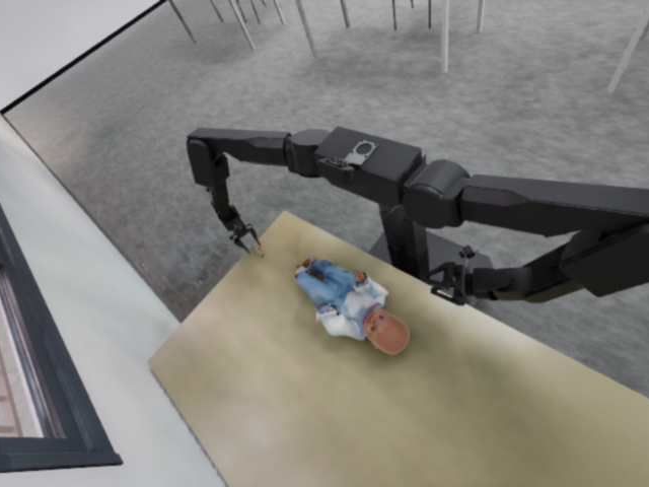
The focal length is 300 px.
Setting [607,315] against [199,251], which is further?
[199,251]

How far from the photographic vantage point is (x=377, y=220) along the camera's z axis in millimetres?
2114

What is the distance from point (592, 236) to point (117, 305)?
1796 millimetres

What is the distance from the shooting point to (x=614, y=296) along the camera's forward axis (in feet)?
4.741

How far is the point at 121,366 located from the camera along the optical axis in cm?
103.3

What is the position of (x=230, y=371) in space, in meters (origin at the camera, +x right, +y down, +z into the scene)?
(-0.317, 0.435, 1.039)

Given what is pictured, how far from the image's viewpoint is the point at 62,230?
197.8 cm

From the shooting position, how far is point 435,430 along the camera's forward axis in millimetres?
779

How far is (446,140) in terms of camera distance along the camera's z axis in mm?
2318

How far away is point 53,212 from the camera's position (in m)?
2.228

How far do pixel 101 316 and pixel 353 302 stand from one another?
1.068 metres

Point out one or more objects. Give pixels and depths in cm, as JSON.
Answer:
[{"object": "baby doll", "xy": [371, 324], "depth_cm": 87.1}]

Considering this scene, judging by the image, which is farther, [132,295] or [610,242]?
[132,295]

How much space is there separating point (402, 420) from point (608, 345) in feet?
3.964

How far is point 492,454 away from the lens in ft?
2.363

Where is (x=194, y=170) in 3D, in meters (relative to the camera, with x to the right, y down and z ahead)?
(-0.432, -0.241, 1.020)

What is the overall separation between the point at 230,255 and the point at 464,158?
6.167 feet

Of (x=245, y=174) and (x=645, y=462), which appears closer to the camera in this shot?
(x=645, y=462)
